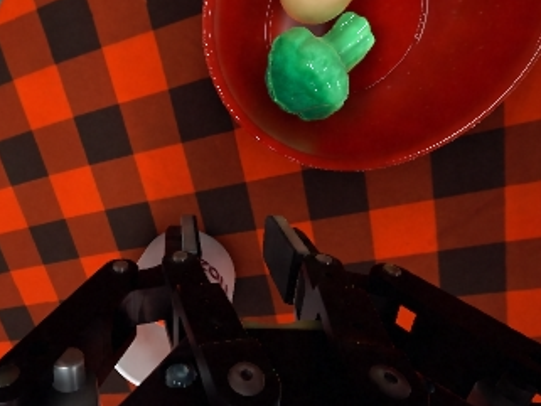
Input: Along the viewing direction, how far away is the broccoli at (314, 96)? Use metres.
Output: Roughly 0.226 m
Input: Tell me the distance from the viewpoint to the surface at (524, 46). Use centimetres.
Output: Roughly 21.9 cm
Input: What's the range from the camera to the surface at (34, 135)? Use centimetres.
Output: Roughly 26.6 cm
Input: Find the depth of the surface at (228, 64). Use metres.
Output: Roughly 0.226 m
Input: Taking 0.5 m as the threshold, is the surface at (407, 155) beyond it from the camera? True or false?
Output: False
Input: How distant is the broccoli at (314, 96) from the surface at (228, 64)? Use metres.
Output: Roughly 0.054 m
